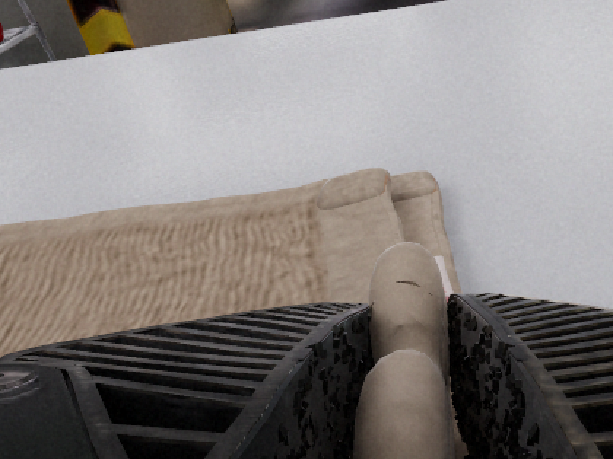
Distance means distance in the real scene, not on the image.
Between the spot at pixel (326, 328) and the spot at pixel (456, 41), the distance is 21 centimeters.
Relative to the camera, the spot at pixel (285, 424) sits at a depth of 6 centimeters.
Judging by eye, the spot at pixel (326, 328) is 8 centimeters from the camera.
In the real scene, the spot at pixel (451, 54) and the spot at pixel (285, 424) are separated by 22 centimeters, point to point.
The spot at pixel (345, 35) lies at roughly 30 centimeters from the camera.
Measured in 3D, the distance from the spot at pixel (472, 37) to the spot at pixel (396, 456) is 22 centimeters.
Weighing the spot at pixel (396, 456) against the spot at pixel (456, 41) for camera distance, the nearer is the spot at pixel (396, 456).
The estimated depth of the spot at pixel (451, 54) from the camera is 26 centimeters.
